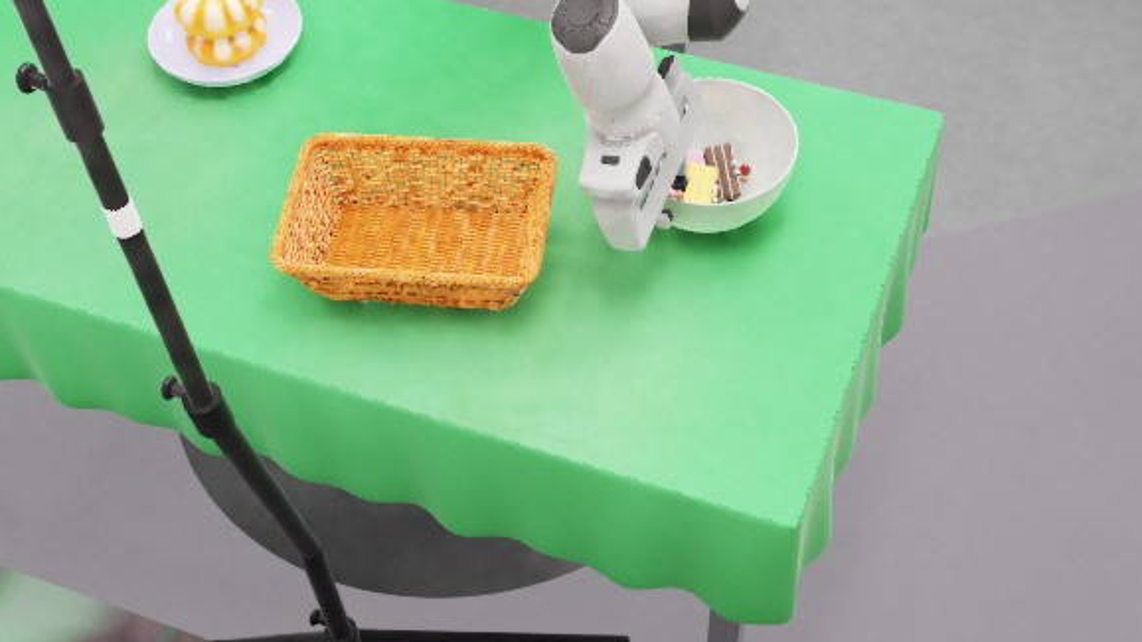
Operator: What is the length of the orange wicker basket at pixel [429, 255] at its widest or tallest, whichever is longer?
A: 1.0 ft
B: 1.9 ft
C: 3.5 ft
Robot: A
